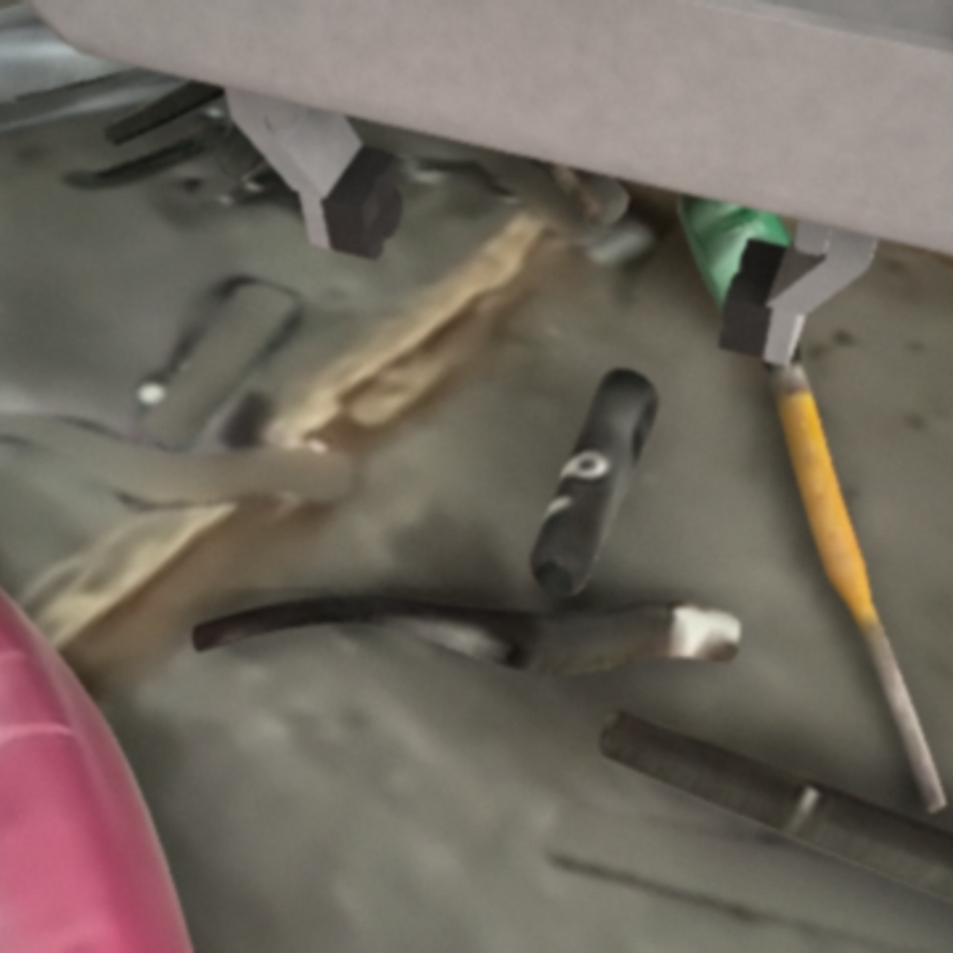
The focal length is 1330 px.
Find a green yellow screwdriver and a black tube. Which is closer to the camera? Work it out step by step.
Green yellow screwdriver: pixel (798, 440), depth ~ 36.7 cm
Black tube: pixel (837, 835), depth ~ 29.2 cm
Compare the depths: 29.2 < 36.7
Answer: black tube
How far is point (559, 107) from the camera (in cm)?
22.3
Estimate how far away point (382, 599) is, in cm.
34.1
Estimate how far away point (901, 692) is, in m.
0.326
